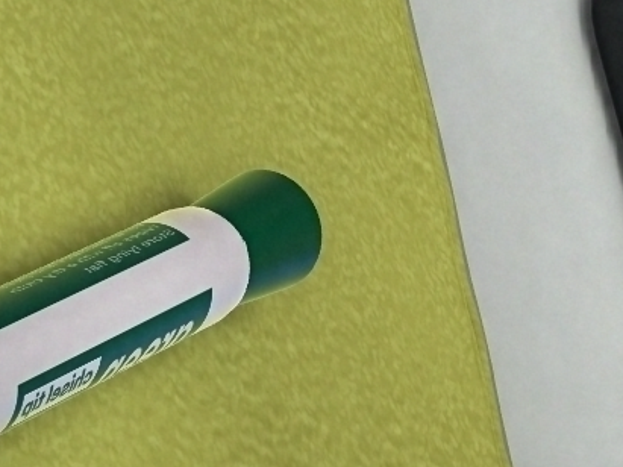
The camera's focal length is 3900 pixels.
(1) Is the gap between the camera and the spot at pixel (585,282) smaller than 0.4 m? Answer in JSON.
Solution: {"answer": false}
(2) What depth would a depth sensor at the camera report for the spot at pixel (564,21)? In m, please. Answer in JSON.
Solution: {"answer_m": 0.767}
(3) i need the depth for the spot at pixel (622,238)
In m, please. Answer in JSON.
Solution: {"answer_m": 0.758}
(4) What's the depth of the spot at pixel (594,384) in this frame? In m, please. Answer in JSON.
Solution: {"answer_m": 0.728}
(5) Please tell me the depth of the spot at pixel (479,150) as seen from the camera. In m, please. Answer in JSON.
Solution: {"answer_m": 0.718}
(6) Depth of the spot at pixel (532,37) from the viewer? In m, please. Answer in JSON.
Solution: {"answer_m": 0.752}
